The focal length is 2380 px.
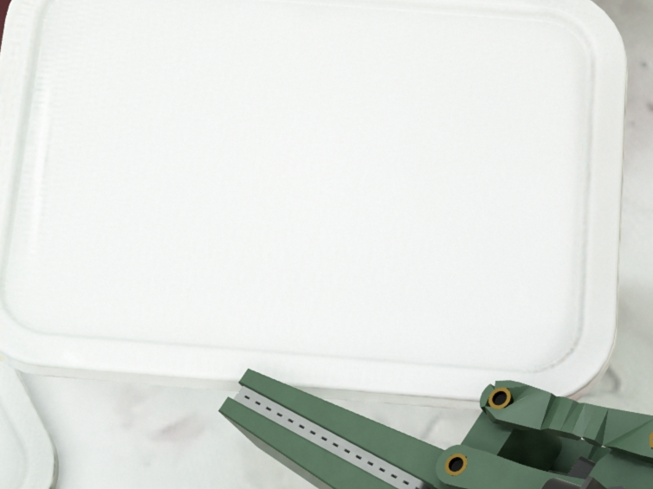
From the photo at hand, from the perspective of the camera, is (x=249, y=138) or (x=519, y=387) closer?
(x=519, y=387)

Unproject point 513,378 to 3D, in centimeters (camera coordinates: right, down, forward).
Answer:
(5.1, 3.7, 65.3)

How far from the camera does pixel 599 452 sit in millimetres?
608

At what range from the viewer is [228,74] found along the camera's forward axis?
27.16 inches

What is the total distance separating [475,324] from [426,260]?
23 mm

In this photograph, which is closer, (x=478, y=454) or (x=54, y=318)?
(x=478, y=454)

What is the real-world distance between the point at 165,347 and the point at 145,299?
16mm

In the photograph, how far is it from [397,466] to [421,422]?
0.670ft

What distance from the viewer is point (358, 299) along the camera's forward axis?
2.177ft

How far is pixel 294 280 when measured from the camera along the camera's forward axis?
2.184ft

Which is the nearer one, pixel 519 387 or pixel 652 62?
pixel 519 387

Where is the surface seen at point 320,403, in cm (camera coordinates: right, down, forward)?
(-0.1, 4.2, 62.5)

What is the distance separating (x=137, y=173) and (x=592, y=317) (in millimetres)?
135

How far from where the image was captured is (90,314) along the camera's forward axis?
26.07 inches

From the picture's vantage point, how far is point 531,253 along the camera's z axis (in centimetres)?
66.9

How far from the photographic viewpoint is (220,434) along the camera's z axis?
80.7cm

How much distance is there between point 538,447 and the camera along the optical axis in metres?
0.604
